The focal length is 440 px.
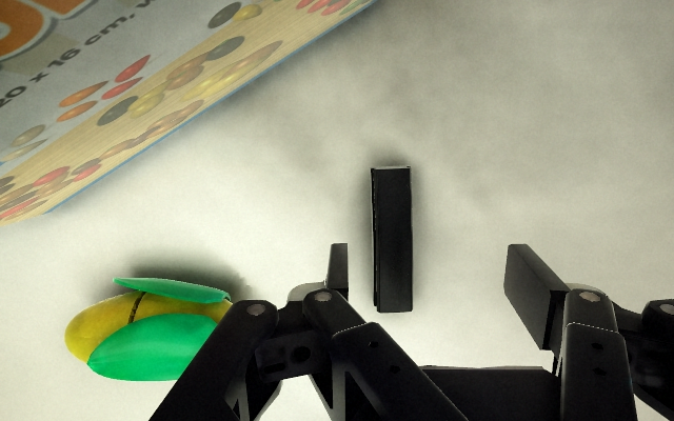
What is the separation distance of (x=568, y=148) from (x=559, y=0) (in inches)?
2.63

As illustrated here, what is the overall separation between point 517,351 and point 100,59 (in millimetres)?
223

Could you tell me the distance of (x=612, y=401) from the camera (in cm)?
8.1

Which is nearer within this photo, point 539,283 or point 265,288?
point 539,283

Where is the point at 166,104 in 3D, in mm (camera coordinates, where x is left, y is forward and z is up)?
(62, 160, 39)

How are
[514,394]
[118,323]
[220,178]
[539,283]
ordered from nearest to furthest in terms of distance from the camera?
[514,394] → [539,283] → [118,323] → [220,178]

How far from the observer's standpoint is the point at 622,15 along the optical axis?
198mm

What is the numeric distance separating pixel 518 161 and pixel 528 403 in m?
0.14

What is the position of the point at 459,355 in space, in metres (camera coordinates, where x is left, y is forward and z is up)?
(-0.064, 0.229, -0.076)

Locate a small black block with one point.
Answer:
(393, 251)

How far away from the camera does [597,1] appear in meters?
0.20

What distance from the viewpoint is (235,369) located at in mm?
98

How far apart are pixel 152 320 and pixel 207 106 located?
9.8 centimetres

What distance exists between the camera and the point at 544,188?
0.698 ft

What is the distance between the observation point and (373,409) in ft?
0.30

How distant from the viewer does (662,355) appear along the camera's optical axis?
0.376ft

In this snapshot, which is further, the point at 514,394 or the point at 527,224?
the point at 527,224

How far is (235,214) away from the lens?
0.713 feet
